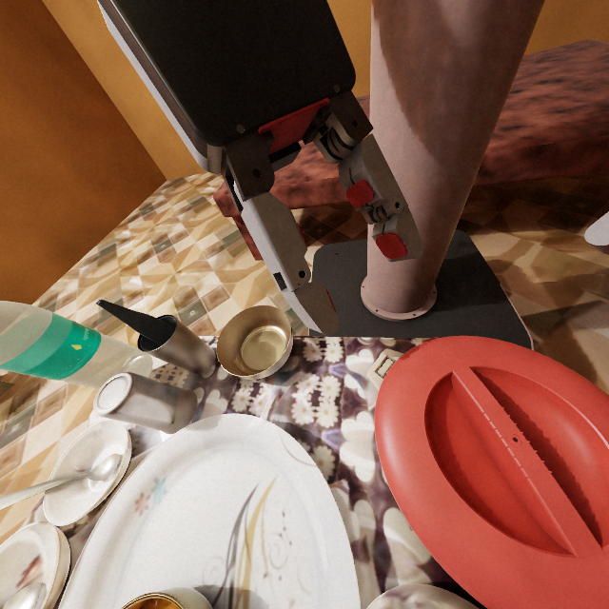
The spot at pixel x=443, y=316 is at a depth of 51.7 cm.
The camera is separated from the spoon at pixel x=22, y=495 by 26.5 cm.
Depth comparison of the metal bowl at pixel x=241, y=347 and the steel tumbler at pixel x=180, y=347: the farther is the metal bowl.
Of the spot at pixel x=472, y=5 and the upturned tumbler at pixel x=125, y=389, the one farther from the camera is the upturned tumbler at pixel x=125, y=389.
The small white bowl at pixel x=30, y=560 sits 26.1 cm from the camera.
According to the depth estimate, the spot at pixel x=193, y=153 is 15.9 cm from the camera.
